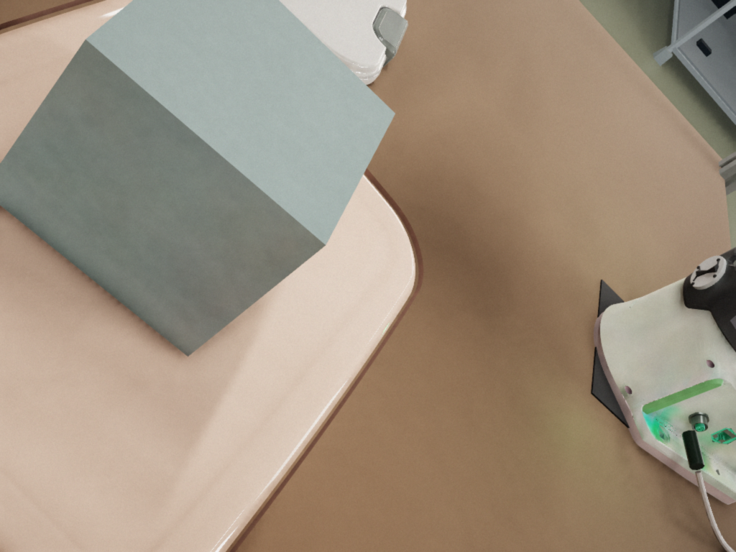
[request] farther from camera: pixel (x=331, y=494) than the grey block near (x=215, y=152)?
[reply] Yes
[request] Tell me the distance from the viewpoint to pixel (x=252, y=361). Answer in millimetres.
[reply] Depth: 339 millimeters.
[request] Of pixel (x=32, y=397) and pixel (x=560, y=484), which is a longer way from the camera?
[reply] Farther: pixel (x=560, y=484)
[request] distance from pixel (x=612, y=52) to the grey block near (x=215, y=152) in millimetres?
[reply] Estimated: 1168 millimeters.
